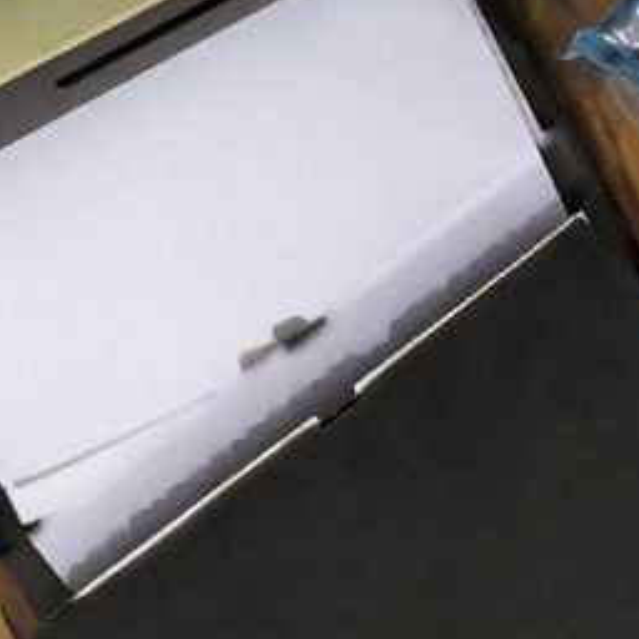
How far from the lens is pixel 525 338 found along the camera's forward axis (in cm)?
42.4

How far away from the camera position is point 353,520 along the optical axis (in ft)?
1.375

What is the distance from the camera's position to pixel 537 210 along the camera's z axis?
1.477ft

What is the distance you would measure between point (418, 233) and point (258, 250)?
5.4cm

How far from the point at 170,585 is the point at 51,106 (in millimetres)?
154

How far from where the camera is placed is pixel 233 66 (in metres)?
0.443

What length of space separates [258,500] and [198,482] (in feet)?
0.102

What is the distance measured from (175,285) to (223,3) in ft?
0.390

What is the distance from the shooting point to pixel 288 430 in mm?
442

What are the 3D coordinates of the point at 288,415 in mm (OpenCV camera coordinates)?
(-11, 32, 442)

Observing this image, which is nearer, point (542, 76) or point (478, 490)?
point (478, 490)

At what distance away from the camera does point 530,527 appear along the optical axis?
1.393 ft

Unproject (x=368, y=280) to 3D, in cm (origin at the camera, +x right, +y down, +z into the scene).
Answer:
(1.6, -1.3, 44.5)

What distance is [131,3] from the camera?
0.985 ft

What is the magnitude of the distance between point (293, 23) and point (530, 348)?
134 millimetres

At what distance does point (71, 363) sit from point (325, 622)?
118 mm

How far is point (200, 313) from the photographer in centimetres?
44.0

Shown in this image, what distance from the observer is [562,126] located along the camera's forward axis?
0.455 meters

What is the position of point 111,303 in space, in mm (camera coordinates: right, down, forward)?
(-70, -5, 437)
